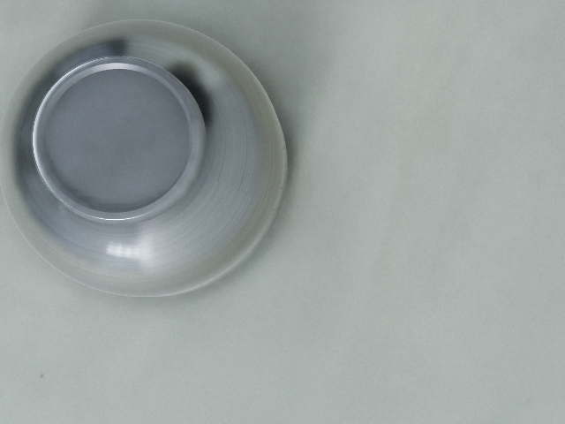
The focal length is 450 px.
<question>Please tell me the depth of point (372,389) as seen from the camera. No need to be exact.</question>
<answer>24 centimeters</answer>
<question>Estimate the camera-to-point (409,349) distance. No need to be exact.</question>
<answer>25 centimeters</answer>
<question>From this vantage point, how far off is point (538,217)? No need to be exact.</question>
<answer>25 centimeters</answer>
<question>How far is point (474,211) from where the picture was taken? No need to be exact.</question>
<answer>25 centimeters</answer>
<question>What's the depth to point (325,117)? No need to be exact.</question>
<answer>25 centimeters</answer>
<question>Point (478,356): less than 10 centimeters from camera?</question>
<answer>no</answer>
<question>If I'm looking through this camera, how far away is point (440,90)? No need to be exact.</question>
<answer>25 centimeters</answer>
